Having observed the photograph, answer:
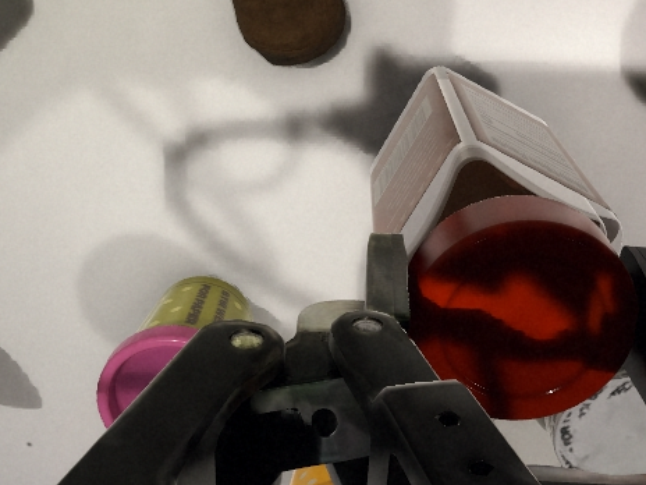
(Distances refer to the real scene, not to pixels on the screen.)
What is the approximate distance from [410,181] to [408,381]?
0.298 feet

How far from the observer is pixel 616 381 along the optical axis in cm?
21.5

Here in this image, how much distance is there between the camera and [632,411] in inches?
8.63

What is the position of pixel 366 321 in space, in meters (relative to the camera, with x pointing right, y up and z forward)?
(0.007, -0.012, 0.128)

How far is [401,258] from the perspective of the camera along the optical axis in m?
0.156

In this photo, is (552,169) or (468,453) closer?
(468,453)

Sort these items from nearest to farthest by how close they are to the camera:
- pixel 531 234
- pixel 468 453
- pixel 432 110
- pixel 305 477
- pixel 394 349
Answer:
pixel 468 453 → pixel 394 349 → pixel 531 234 → pixel 432 110 → pixel 305 477

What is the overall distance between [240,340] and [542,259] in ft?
0.198

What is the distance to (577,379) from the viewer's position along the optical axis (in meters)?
0.158

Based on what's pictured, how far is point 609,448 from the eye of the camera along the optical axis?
0.738 ft

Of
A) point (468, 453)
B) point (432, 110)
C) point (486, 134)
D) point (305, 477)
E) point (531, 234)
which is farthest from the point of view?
point (305, 477)

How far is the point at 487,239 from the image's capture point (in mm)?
147

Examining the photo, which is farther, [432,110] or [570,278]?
[432,110]

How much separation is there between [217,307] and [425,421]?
189mm

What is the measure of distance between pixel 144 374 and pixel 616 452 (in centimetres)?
14.5

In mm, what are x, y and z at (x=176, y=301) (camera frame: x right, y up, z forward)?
(-51, -21, 281)

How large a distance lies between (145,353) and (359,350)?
15.5 cm

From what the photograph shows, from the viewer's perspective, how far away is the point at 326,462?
12.7 centimetres

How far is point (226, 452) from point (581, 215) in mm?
81

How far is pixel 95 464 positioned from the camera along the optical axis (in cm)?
9.5

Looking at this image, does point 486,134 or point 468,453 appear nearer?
point 468,453

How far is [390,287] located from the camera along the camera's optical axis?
0.473 ft

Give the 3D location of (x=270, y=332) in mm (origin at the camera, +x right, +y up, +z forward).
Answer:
(-8, -14, 123)
